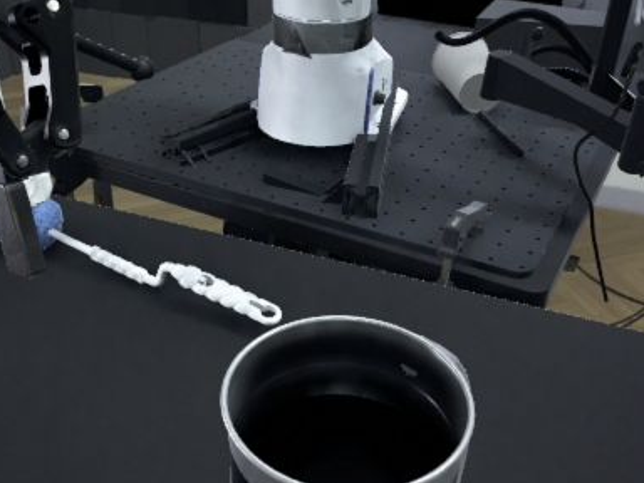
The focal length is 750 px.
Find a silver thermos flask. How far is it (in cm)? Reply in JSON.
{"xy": [321, 426], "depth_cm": 30.8}
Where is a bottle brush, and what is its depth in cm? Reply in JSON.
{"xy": [47, 235], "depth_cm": 72.3}
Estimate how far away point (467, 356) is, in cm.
60.1
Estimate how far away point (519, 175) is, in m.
0.870
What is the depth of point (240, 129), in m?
0.941
